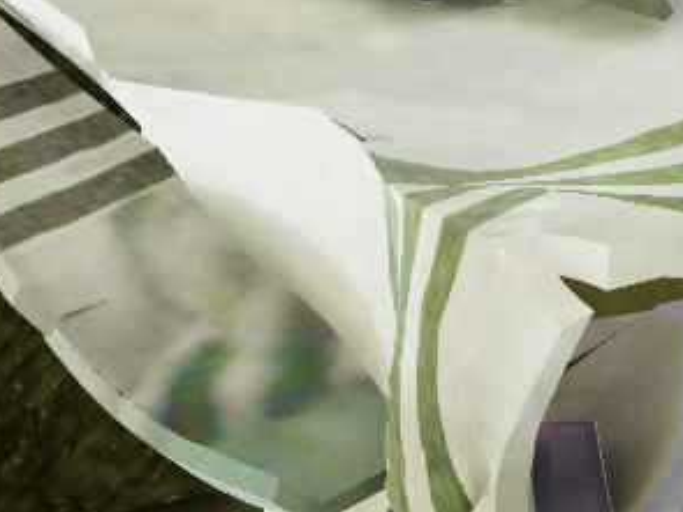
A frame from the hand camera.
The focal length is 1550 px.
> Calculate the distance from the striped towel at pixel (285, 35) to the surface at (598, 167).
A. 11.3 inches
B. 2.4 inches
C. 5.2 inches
B
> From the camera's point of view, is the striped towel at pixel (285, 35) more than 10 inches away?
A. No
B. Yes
A
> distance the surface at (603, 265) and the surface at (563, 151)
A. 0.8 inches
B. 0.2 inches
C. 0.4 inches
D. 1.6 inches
D
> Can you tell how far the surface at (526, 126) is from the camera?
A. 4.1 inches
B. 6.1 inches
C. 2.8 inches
B
